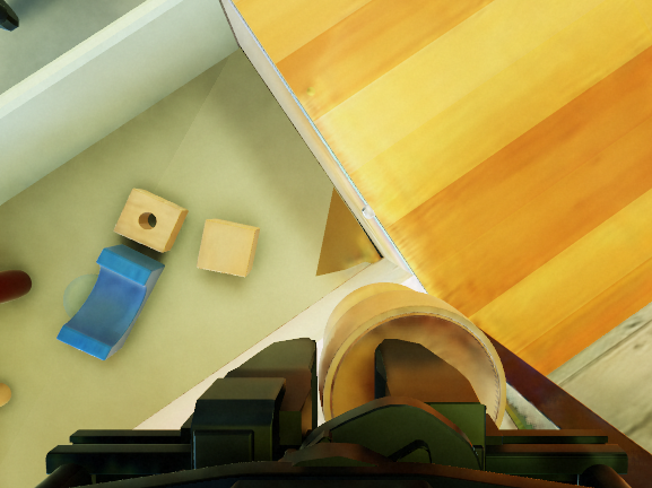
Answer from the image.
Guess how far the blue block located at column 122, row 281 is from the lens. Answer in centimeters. It's 29.0 cm away.
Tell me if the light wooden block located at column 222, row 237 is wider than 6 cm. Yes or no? No.
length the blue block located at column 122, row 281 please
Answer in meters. It comes to about 0.065 m.
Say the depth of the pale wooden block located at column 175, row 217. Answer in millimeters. That's 288 mm.
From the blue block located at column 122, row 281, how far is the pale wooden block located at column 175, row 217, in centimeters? Somewhere around 5.1 cm.
